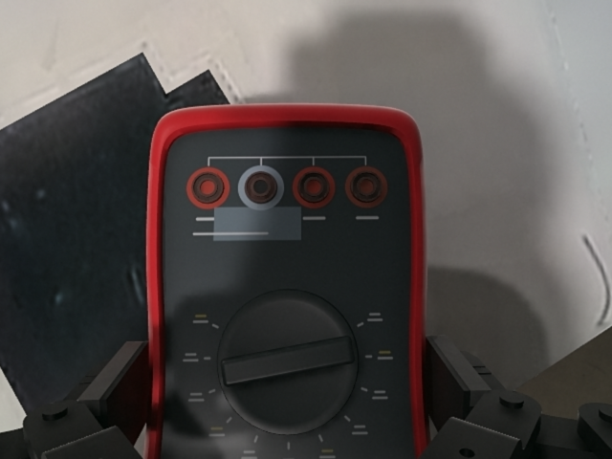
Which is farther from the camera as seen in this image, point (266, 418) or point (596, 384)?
point (596, 384)

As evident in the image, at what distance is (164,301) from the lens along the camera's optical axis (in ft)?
0.449

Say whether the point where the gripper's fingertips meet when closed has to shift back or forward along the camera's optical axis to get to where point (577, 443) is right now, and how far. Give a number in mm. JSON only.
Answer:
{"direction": "back", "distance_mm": 55}

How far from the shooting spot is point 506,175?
0.773 feet

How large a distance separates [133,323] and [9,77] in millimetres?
136

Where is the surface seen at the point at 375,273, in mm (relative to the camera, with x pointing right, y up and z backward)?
(21, -13, -139)

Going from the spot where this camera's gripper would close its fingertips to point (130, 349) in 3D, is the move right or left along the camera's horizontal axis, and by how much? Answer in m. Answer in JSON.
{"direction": "left", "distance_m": 0.045}

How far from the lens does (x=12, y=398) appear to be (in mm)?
212

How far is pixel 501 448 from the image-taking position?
0.257 feet

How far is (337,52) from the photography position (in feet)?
0.786

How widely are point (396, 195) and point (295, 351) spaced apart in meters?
0.055

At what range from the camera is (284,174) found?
0.469ft

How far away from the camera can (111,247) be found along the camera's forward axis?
222mm

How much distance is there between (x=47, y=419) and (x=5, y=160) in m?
0.173

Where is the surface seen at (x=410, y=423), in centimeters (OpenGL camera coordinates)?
(3.0, -5.5, -13.3)

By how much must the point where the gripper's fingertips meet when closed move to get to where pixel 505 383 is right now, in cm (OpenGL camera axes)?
(10.0, -3.1, -7.2)

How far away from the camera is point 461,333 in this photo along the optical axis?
0.738 feet

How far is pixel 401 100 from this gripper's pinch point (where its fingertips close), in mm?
148

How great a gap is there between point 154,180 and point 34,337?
0.419ft

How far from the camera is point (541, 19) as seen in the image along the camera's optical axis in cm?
24.7

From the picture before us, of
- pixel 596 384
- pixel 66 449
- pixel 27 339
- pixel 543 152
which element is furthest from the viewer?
pixel 596 384

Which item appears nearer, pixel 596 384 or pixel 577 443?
pixel 577 443

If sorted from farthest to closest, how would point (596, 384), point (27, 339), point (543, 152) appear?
point (596, 384)
point (543, 152)
point (27, 339)

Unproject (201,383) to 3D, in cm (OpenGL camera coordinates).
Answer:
(-3.0, -4.4, -13.4)

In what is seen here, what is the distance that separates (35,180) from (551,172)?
0.254 metres

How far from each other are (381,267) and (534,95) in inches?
6.35

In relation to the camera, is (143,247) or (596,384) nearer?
(143,247)
